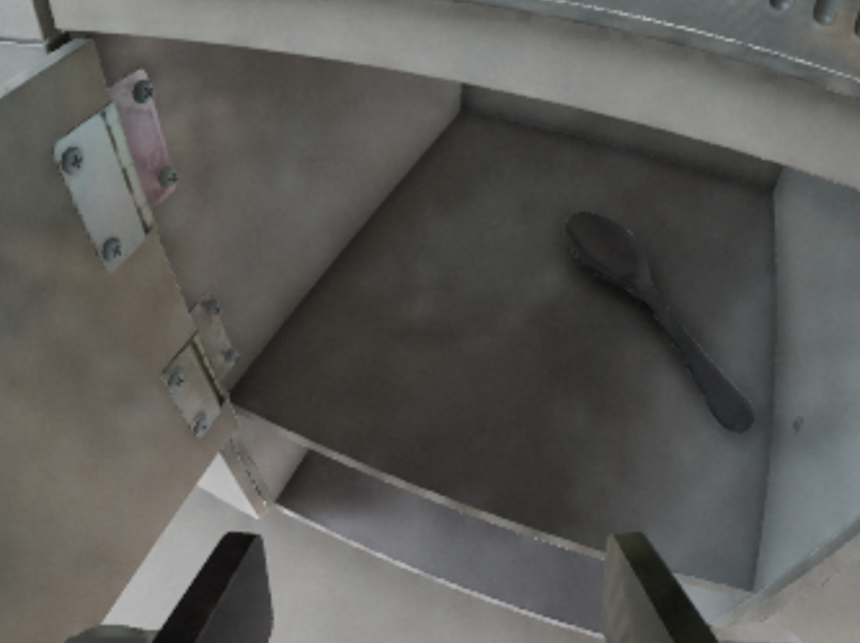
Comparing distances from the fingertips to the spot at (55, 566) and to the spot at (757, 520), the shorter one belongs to the spot at (55, 566).
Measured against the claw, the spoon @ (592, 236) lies right.
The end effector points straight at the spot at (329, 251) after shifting 2in left and 2in up.
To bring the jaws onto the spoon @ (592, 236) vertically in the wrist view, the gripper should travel 2in up.
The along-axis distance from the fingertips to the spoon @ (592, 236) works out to 9in.
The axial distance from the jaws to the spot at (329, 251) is 9in.
